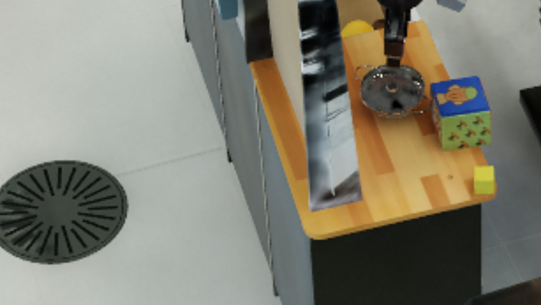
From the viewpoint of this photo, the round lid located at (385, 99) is 4.05 meters away.
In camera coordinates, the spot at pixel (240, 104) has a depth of 4.47 meters.
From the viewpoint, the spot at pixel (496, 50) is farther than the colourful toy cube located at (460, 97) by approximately 1.00 meters.
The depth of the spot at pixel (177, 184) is 4.79 meters.
